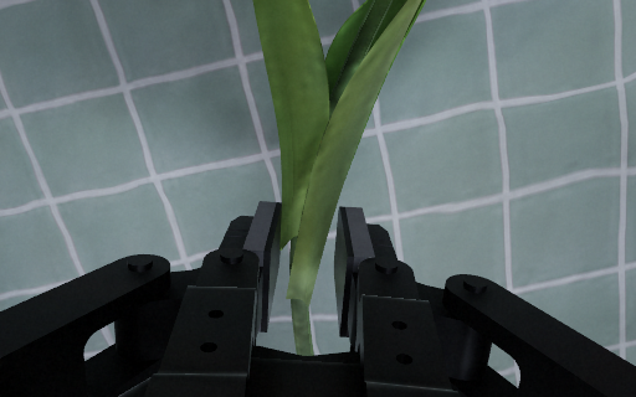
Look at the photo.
Looking through the camera, the tulip at 331,125 is about 13.7 cm away.
The spot at pixel 45,300 appears at a camera distance of 9.5 cm.
The distance from the spot at pixel 419,285 to the spot at pixel 88,277 is 7.0 cm.
From where the picture was taken, the spot at pixel 324,235 is about 15.5 cm away.
